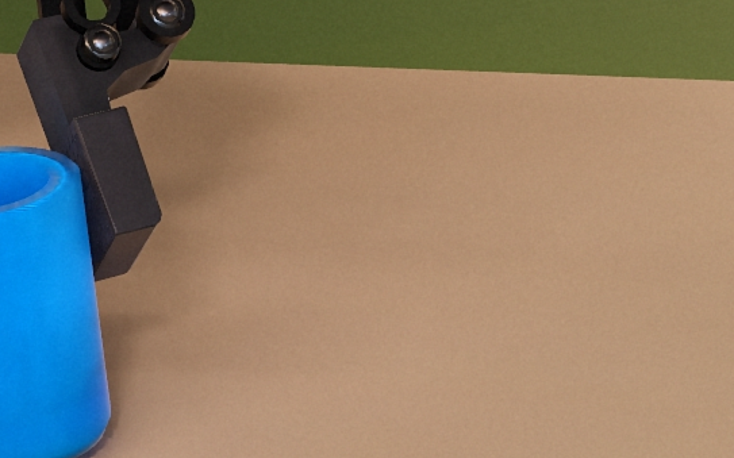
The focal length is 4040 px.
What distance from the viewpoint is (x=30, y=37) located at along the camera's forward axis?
53.3 cm

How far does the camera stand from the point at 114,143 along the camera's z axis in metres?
0.52

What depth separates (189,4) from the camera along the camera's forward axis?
0.54 m

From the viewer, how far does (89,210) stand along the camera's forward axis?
0.53m

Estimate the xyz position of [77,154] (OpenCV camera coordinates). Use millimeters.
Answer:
(-38, -10, 525)

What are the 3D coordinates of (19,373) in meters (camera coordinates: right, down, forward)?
(-0.045, 0.019, 0.521)

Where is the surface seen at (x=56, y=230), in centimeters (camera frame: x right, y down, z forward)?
(-4.0, 0.0, 51.7)

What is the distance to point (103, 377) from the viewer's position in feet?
1.75

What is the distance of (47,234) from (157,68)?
3.7 cm

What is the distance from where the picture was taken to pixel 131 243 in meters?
0.53

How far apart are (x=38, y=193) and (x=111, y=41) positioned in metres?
0.02

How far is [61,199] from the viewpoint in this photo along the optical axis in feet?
1.70

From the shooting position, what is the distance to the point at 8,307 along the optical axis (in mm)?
517

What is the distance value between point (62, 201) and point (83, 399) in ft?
0.09

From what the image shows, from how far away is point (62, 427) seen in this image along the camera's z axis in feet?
1.73

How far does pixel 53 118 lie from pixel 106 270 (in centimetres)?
2.1
